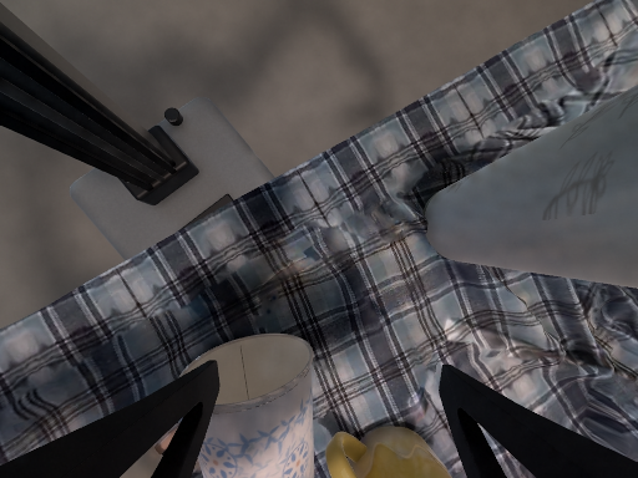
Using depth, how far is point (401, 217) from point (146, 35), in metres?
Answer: 1.219
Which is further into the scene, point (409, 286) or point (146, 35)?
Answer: point (146, 35)
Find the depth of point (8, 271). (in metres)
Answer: 0.866
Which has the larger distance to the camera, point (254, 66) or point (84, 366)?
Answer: point (254, 66)
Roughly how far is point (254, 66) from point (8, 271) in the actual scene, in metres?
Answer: 1.076
